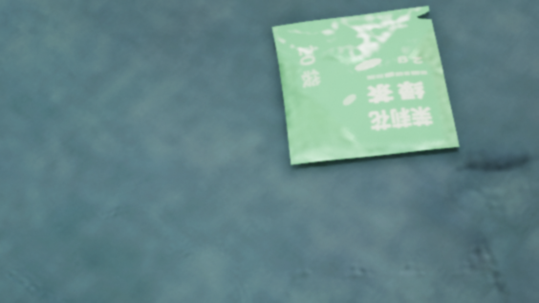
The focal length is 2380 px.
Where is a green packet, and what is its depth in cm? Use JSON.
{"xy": [376, 99], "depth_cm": 127.2}
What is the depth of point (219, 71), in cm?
129.8
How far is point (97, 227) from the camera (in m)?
1.230
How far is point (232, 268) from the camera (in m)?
1.209
